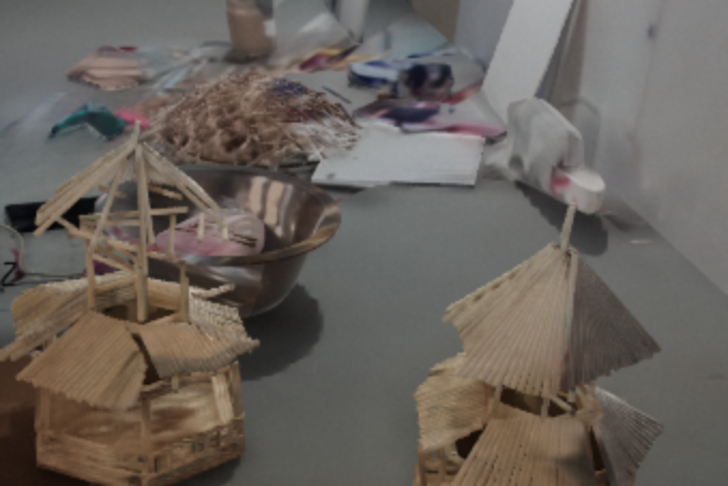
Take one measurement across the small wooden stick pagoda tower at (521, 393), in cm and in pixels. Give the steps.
Actual size ~ 18.9 cm
Edges: (432, 369), (661, 432)
Size in the image = sqrt((661 - 432)**2 + (432 - 369)**2) = 238 px
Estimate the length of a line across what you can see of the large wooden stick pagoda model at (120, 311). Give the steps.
Actual size ~ 27.3 cm
Edges: (71, 178), (183, 479)
Size in the image = sqrt((183 - 71)**2 + (479 - 178)**2) = 321 px
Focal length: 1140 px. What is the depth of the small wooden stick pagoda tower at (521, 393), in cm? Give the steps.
Distance = focal length * actual size / size in the image = 1140 * 18.9 / 238 = 90.5 cm
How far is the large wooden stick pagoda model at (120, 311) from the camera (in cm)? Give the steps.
Distance = focal length * actual size / size in the image = 1140 * 27.3 / 321 = 97.0 cm
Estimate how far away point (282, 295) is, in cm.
125.0
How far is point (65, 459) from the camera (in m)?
0.980
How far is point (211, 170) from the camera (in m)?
1.372
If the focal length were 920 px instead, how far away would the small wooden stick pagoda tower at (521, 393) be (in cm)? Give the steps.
Distance = focal length * actual size / size in the image = 920 * 18.9 / 238 = 73.1 cm
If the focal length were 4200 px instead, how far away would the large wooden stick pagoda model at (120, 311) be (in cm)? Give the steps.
Distance = focal length * actual size / size in the image = 4200 * 27.3 / 321 = 357.2 cm
